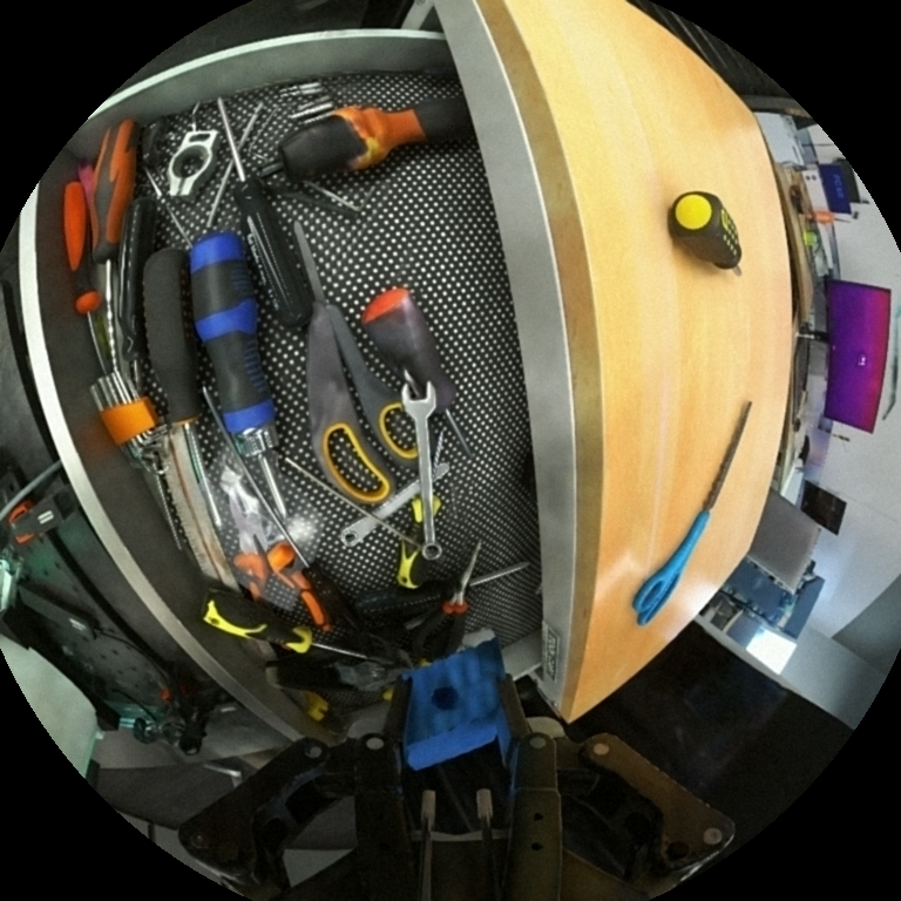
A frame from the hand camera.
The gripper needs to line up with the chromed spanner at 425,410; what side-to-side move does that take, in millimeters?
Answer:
17mm left
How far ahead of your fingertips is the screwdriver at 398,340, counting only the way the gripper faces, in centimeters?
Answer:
7.9cm
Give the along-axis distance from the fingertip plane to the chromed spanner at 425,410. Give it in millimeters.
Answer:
96mm
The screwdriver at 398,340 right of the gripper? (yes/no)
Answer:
No
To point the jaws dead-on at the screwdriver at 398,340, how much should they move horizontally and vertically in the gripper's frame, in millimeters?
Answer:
32mm left, then 160mm up
